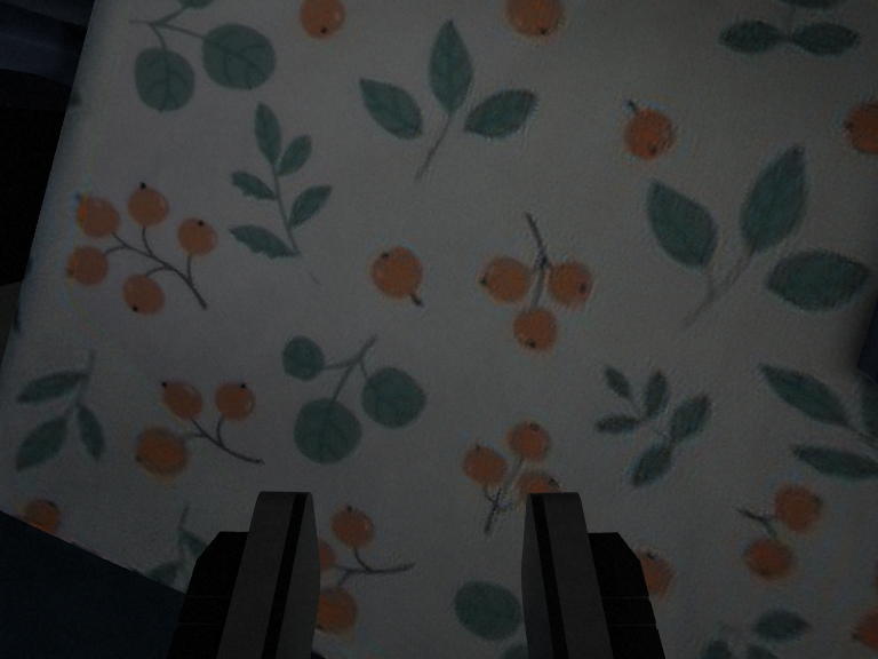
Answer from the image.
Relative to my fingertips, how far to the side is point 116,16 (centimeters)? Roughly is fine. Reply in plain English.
The lateral shift required before the jaws line up with point 116,16 is 15 cm to the left.
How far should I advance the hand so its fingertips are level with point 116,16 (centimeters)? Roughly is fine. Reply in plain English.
Measured along the approach axis, the fingertips are short of point 116,16 by 36 cm.
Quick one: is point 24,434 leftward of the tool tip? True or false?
true
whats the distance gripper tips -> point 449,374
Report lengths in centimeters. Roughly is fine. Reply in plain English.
The separation between the fingertips and point 449,374 measures 33 cm.
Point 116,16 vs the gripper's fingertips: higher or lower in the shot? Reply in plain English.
Point 116,16 is higher in the shot.
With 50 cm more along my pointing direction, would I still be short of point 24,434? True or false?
false
